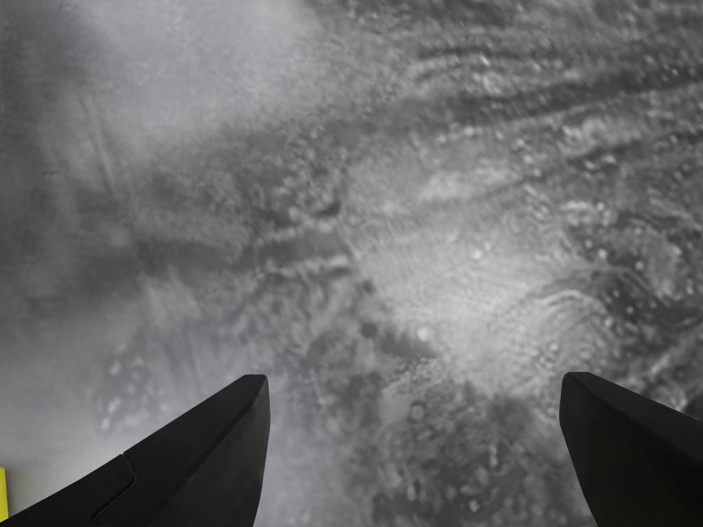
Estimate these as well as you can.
The planar move that aligns the end effector with the surface at (x=369, y=141) is 0.2 inches to the left and 1.3 inches up.
Laterally, the surface at (x=300, y=274) lies away from the gripper tips by 1.2 inches to the left.
The distance between the lens and the surface at (x=369, y=141) is 9.0 inches.
The camera is separated from the surface at (x=300, y=274) by 8.4 inches.
Right now, the surface at (x=407, y=154) is 5.4 inches from the gripper tips.
